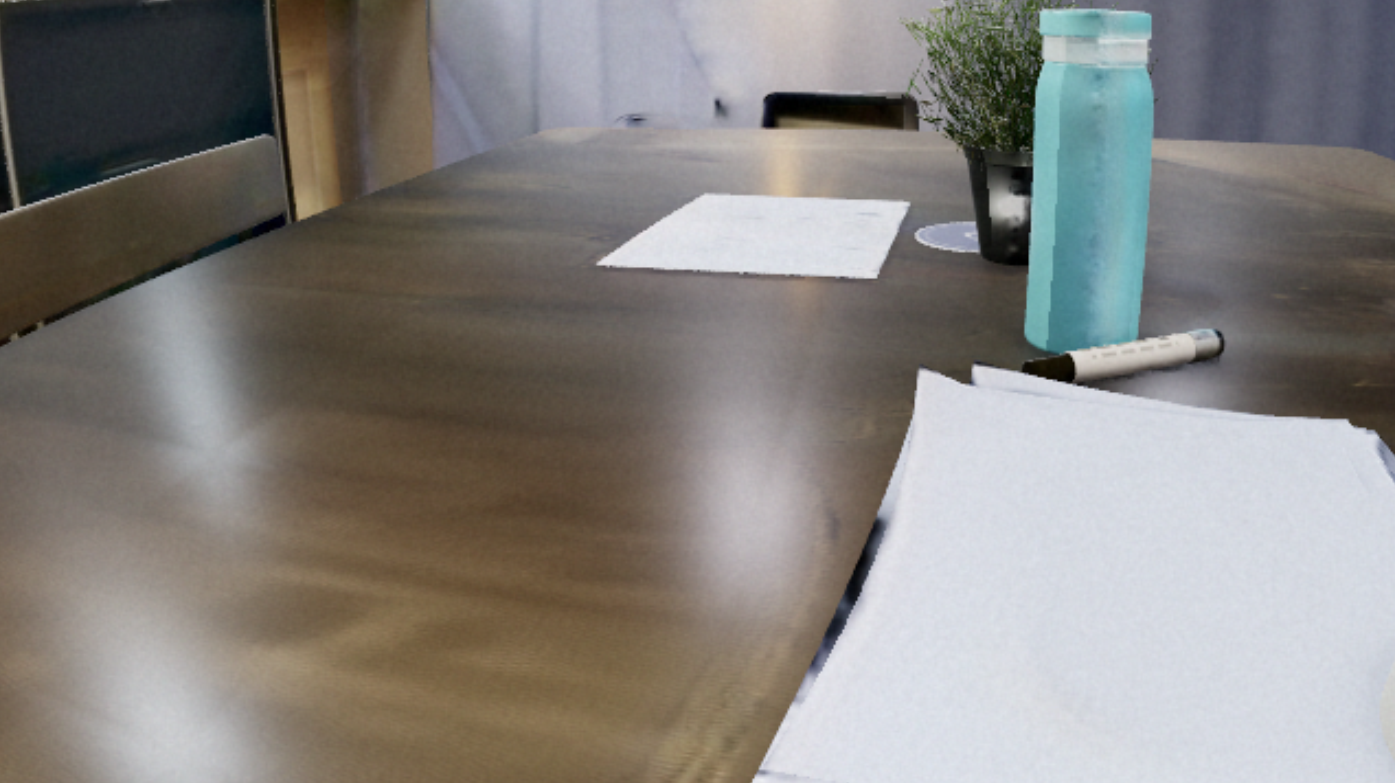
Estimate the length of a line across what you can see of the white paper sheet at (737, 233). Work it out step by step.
Real size ≈ 22.2 cm
Opposite edges: (645, 230), (892, 239)
Size in the image = √((892 − 645)² + (239 − 230)²) = 247 px
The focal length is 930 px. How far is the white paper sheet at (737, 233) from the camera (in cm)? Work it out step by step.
Depth = focal length × real size / size in the image = 930 × 22.2 / 247 = 83.6 cm
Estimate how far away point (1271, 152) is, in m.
1.24
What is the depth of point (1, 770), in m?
0.19
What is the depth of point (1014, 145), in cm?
70.0
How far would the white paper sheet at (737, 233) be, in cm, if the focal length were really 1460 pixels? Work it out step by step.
Depth = focal length × real size / size in the image = 1460 × 22.2 / 247 = 131.2 cm
